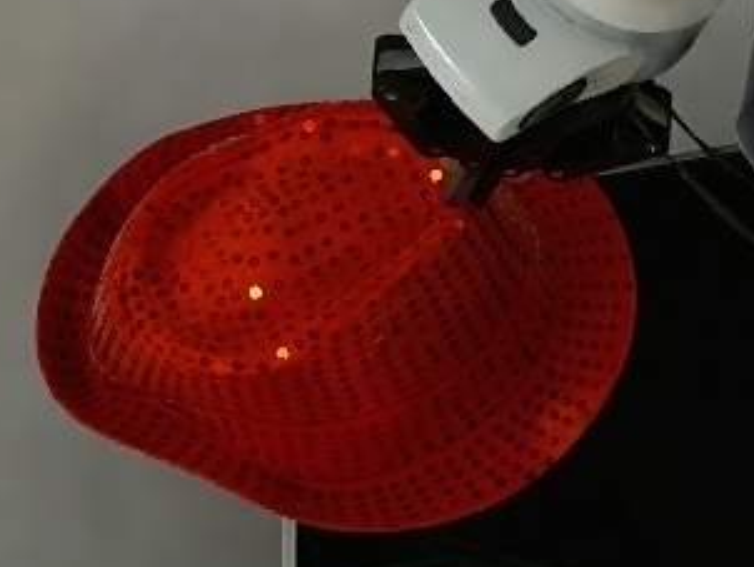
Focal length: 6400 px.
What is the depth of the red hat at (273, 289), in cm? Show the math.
Real size ≈ 24.6 cm
Endpoints: (73, 219), (602, 404)
Size in the image = sqrt((602 - 73)^2 + (404 - 219)^2) = 560 px
Distance from the camera = focal length * real size / size in the image = 6400 * 24.6 / 560 = 281.1 cm
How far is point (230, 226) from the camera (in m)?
2.69
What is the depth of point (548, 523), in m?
2.86
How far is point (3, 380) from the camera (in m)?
2.90
